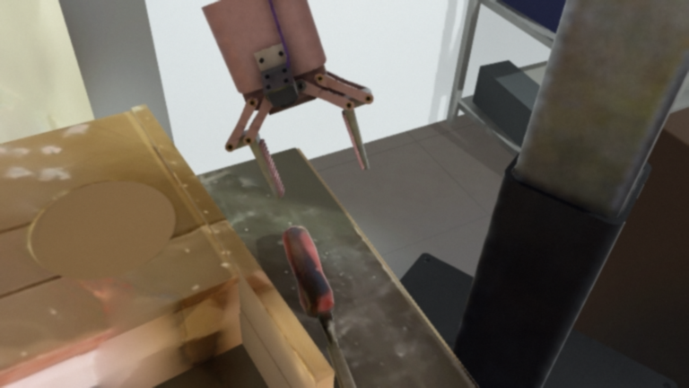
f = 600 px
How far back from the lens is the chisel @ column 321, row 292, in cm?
60.9 centimetres

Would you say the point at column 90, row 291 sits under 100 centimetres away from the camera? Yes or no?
Yes

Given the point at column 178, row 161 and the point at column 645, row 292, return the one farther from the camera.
The point at column 645, row 292

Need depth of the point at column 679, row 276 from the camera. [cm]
110.8 centimetres

